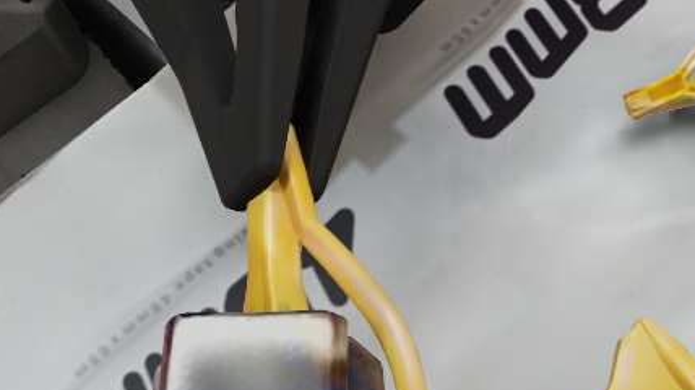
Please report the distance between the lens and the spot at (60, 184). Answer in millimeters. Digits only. 251
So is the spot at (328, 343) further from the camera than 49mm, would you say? Yes.
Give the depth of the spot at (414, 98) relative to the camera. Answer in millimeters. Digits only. 258
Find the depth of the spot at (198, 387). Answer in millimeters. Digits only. 95
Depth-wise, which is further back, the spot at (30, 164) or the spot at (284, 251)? spot at (30, 164)
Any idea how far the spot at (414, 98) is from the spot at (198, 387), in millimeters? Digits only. 176
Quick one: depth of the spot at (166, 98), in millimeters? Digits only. 262
